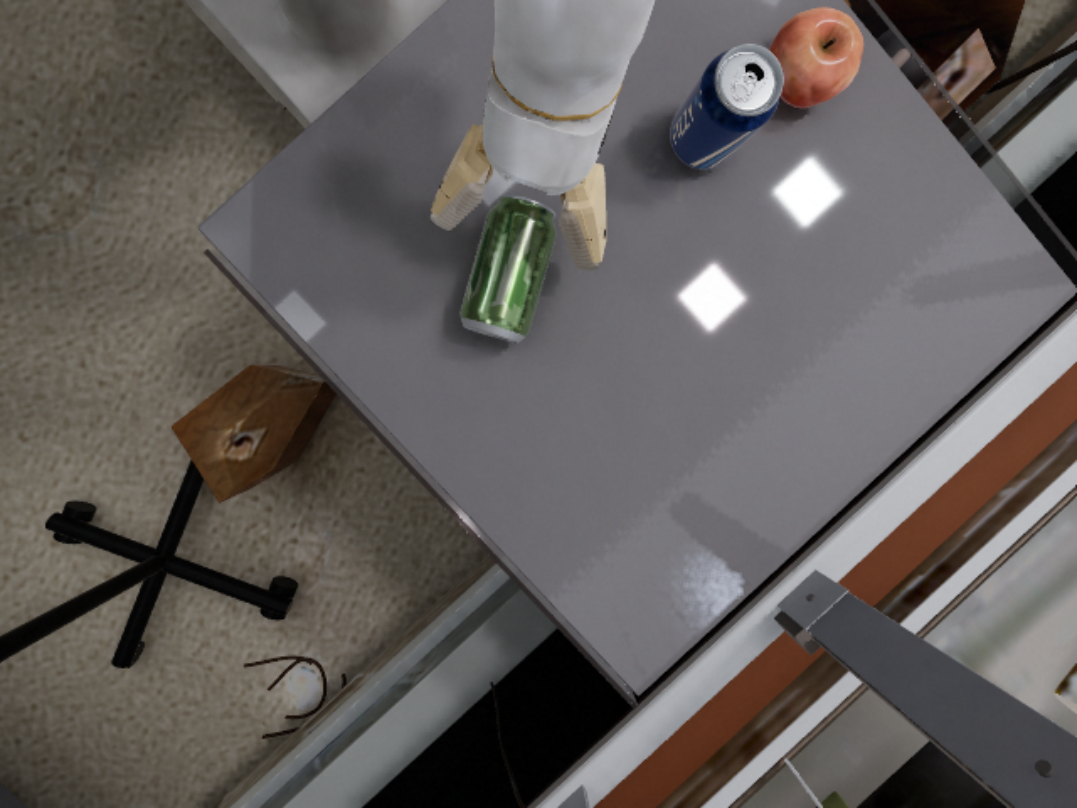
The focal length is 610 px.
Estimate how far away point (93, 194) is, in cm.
138.4
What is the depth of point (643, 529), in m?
0.613
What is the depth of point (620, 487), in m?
0.610
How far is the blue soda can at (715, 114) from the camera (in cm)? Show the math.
Actual size ≈ 11.9 cm
Edge pixels: (676, 154), (775, 55)
Apparent size = √((775 - 676)² + (154 - 55)²) = 140 px
Depth = focal length × actual size / apparent size = 610 × 11.9 / 140 = 51.9 cm
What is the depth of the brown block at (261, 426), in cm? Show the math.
Actual size ≈ 22.1 cm
Edge pixels: (227, 382), (290, 464)
Apparent size = √((290 - 227)² + (464 - 382)²) = 103 px
Depth = focal length × actual size / apparent size = 610 × 22.1 / 103 = 130.9 cm
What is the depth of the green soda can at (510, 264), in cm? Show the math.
Actual size ≈ 12.5 cm
Edge pixels: (490, 336), (529, 198)
Apparent size = √((529 - 490)² + (336 - 198)²) = 143 px
Depth = focal length × actual size / apparent size = 610 × 12.5 / 143 = 53.3 cm
